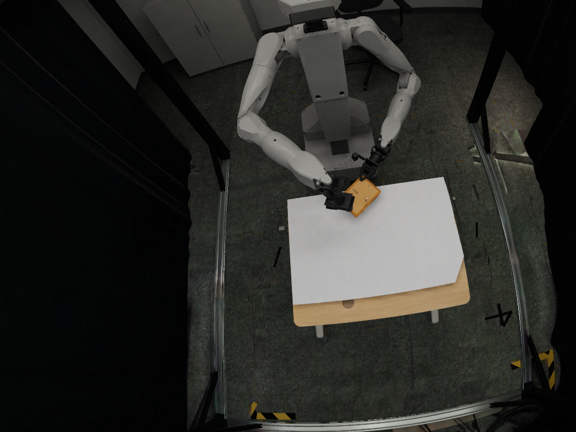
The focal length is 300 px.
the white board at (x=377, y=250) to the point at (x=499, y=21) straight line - 159 centimeters
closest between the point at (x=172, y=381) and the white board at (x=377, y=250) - the white board at (x=377, y=250)
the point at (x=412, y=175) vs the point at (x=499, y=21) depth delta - 90 centimeters
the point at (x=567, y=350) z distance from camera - 125 centimeters
